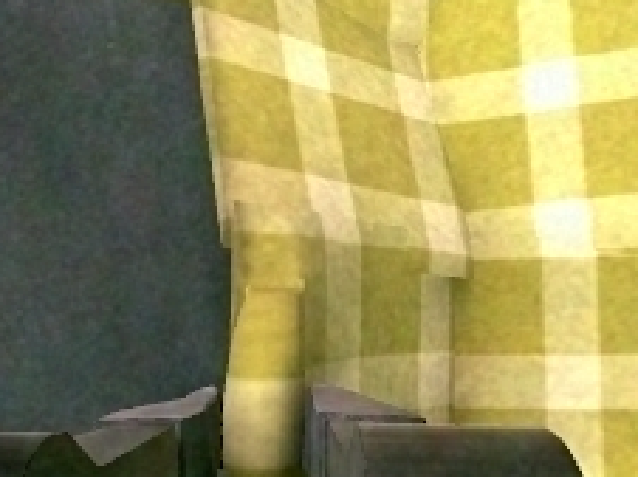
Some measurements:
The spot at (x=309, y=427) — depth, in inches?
Roughly 5.4 inches.
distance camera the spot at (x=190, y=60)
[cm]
27.7 centimetres.
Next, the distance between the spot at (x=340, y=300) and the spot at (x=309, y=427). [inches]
Around 1.6 inches.
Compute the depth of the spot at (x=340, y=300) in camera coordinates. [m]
About 0.173 metres.
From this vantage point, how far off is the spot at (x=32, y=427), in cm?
The depth is 28.7 centimetres.
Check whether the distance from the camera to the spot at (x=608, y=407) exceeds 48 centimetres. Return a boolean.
false
